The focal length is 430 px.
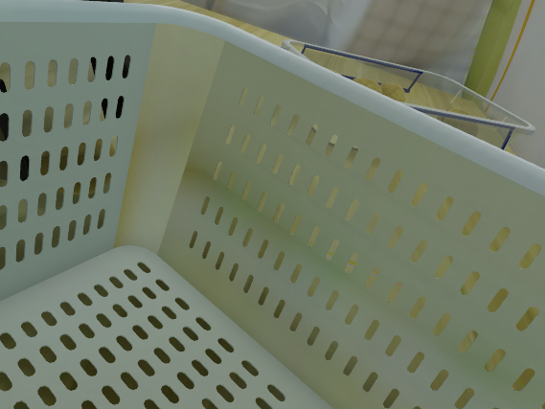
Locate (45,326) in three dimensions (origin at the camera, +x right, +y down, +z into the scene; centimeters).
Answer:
(-8.0, 4.3, 14.1)

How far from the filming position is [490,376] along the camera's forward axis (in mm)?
141

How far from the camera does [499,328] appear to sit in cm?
14.0

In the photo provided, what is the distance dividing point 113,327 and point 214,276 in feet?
0.148

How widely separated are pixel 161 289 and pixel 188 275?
1.4 cm

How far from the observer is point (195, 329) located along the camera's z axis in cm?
16.5

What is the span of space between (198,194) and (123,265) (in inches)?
1.76

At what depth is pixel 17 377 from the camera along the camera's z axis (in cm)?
12.4

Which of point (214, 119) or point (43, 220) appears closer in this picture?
point (43, 220)

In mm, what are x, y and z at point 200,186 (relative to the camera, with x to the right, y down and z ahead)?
(-31, -8, 179)

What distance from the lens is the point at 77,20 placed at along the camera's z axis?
13.1 centimetres

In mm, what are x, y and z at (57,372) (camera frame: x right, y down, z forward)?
(-69, 54, 131)

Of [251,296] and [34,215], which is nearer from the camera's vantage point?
[34,215]

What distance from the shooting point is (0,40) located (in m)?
0.112

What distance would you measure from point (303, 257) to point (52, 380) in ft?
0.309

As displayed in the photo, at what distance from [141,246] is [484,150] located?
0.137 meters

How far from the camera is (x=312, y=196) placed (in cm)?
16.0

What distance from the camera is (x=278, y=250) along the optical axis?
6.54 inches

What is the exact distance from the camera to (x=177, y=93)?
17.7cm

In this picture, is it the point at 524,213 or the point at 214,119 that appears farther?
the point at 214,119

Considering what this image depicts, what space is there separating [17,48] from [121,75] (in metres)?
0.042
